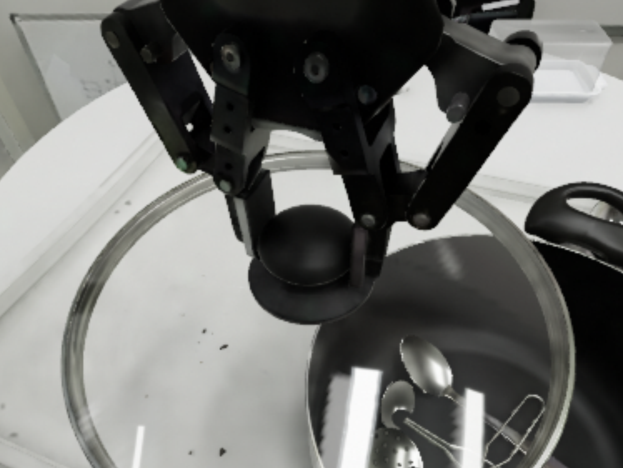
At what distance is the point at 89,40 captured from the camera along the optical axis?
136.0cm

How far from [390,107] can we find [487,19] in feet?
3.73

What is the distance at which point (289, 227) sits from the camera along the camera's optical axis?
0.20 meters

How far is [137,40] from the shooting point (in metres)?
0.16

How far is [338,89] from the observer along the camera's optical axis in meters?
0.13

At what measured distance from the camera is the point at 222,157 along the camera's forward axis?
178 mm

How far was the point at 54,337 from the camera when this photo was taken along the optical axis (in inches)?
15.71

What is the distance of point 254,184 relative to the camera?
198 millimetres

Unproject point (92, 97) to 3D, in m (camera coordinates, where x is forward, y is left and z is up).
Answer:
(1.465, 0.668, 0.404)

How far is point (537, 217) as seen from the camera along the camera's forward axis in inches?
14.05

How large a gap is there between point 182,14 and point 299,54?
0.04 metres

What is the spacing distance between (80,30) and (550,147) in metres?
1.27

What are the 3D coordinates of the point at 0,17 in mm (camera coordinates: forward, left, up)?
(1397, 889, 607)

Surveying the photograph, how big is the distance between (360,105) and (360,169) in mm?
18

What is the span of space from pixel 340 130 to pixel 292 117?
0.065 feet

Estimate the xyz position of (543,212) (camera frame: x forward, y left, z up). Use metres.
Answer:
(0.357, -0.171, 0.014)

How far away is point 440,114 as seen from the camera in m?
0.66
